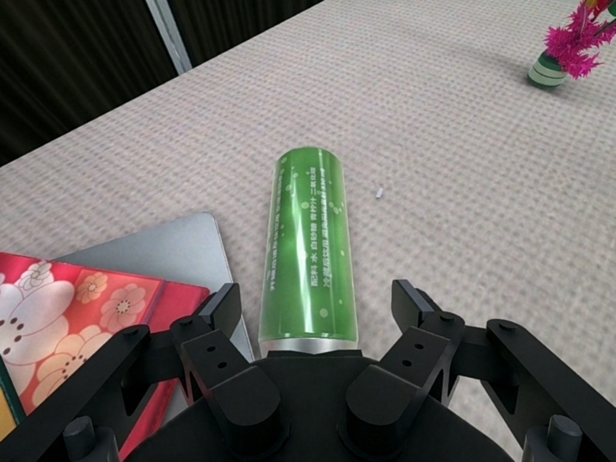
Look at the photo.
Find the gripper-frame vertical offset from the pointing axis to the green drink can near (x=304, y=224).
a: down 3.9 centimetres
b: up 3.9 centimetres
b
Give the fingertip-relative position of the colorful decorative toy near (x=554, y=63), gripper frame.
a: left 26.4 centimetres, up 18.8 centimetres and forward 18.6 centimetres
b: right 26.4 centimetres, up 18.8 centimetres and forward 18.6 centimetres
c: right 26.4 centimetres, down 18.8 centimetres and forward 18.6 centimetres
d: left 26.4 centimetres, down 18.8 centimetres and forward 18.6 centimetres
b
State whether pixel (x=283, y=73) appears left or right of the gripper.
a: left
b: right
a
